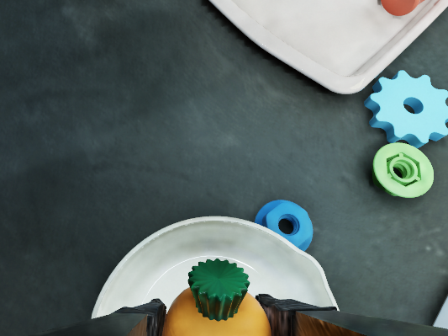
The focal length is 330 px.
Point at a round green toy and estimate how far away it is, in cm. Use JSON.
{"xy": [419, 178], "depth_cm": 19.8}
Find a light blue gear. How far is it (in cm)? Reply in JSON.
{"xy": [427, 125], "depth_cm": 21.2}
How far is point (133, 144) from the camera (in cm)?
22.3
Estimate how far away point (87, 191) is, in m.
0.21
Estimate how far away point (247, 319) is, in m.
0.09
